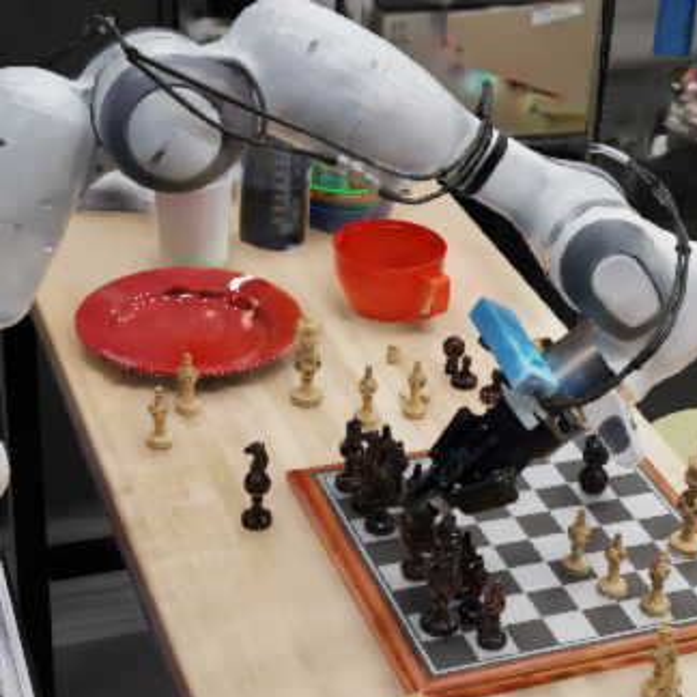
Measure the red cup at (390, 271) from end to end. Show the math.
Real size ≈ 12.8 cm
Edge pixels: (335, 271), (442, 271)
Apparent size = 442 - 335 = 107 px
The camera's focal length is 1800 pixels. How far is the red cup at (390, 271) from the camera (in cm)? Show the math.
Depth = focal length · real size / apparent size = 1800 · 12.8 / 107 = 215.3 cm
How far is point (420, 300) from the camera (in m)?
2.153
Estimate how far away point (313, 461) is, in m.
1.887
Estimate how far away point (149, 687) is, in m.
3.046
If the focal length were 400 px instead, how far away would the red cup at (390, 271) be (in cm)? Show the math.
Depth = focal length · real size / apparent size = 400 · 12.8 / 107 = 47.9 cm
